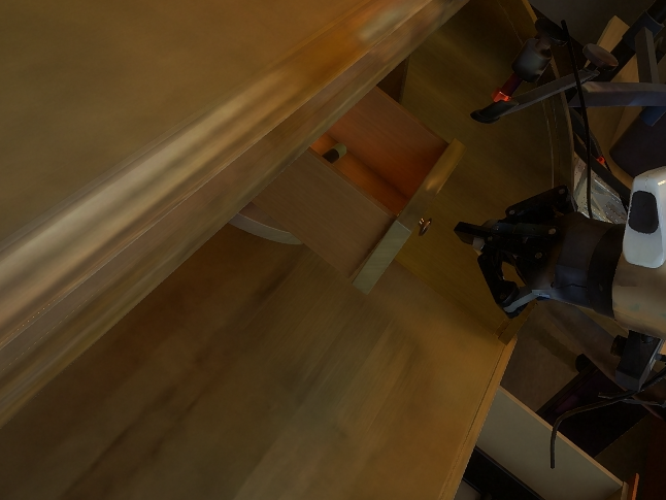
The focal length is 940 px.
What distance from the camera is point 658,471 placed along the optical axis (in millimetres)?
2423

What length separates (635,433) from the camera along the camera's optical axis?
2.640 m

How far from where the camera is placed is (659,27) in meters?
1.556

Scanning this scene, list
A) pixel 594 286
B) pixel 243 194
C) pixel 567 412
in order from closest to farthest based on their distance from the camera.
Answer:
1. pixel 243 194
2. pixel 594 286
3. pixel 567 412

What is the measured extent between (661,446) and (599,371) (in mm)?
1301

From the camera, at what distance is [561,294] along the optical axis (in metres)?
0.759

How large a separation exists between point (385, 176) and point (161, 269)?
590 mm

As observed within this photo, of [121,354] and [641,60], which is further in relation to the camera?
[641,60]

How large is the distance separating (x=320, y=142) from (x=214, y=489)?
0.378 meters

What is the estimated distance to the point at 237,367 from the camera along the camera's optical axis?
3.098 feet

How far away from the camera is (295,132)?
569 mm

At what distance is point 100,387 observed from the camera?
842 mm

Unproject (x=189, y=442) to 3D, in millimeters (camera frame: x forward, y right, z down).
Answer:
(851, -130, 174)

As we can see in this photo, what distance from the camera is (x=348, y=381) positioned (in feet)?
3.330

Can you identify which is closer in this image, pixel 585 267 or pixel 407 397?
pixel 585 267

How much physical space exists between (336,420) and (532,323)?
1874 millimetres

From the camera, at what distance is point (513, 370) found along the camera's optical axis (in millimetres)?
2537

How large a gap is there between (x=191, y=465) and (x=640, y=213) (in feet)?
1.444

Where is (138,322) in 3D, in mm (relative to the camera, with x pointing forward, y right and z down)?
(917, -189, 70)

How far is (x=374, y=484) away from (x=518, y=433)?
0.383 m

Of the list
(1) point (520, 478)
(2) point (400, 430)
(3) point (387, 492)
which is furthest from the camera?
(1) point (520, 478)

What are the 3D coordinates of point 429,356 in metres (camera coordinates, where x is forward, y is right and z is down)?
(1.118, 0.115, 0.127)
